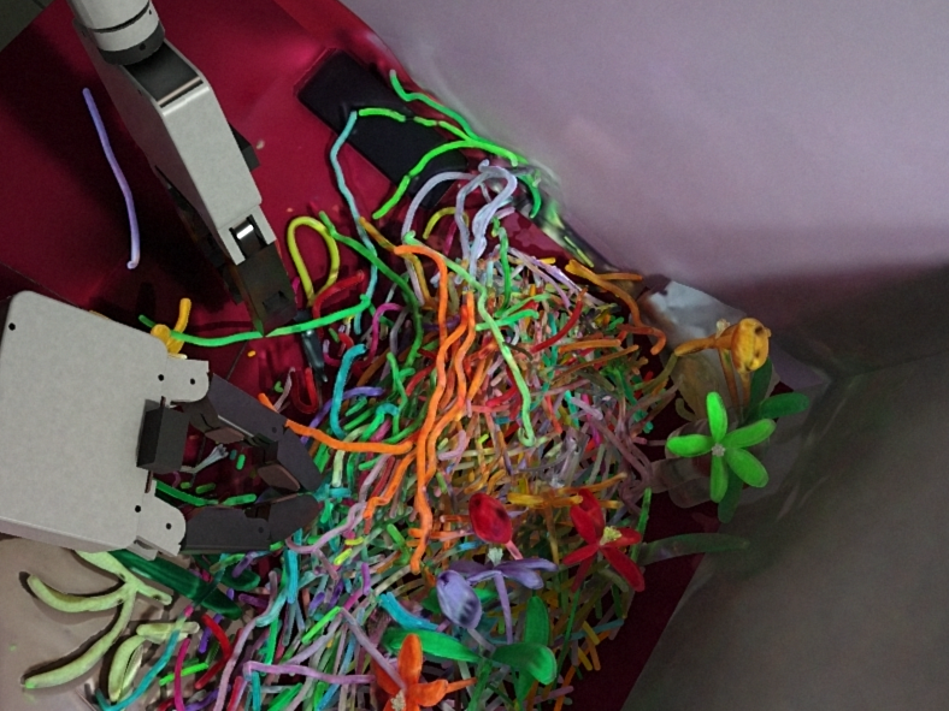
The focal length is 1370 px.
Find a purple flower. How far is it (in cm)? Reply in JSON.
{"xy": [457, 600], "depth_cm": 108.0}
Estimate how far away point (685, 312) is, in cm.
134.0
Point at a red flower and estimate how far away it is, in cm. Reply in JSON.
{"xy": [589, 519], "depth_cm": 112.8}
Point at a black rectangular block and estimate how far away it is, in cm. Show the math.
Location: (388, 138)
Opposite edges: (315, 70), (420, 161)
Apparent span = √((420 − 315)² + (161 − 70)²) = 139 px
True span ≈ 13.2 cm
Distance = focal length × true span ÷ apparent span = 1370 × 13.2 ÷ 139 = 130.1 cm
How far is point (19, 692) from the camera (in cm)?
103.5
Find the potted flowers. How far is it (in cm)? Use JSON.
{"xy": [728, 478], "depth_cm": 117.3}
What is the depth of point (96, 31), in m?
0.919
